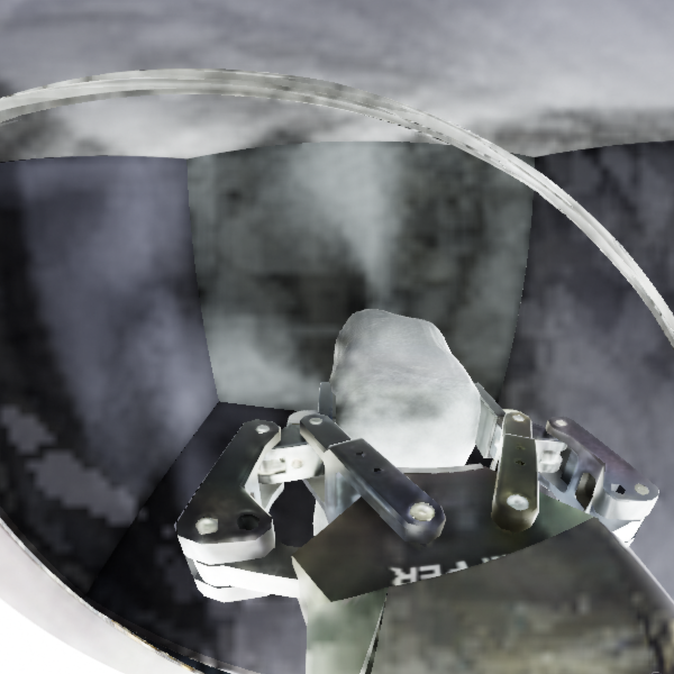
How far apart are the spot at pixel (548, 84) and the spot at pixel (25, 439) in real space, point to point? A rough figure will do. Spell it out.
thirty-four centimetres
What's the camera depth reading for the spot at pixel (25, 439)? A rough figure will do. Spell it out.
fifteen centimetres
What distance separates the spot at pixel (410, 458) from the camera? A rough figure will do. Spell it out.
fourteen centimetres
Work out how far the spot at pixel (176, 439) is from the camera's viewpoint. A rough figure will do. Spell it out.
thirty-four centimetres
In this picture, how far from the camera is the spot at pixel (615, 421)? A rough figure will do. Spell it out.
fifteen centimetres
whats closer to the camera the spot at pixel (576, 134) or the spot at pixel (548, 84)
the spot at pixel (548, 84)
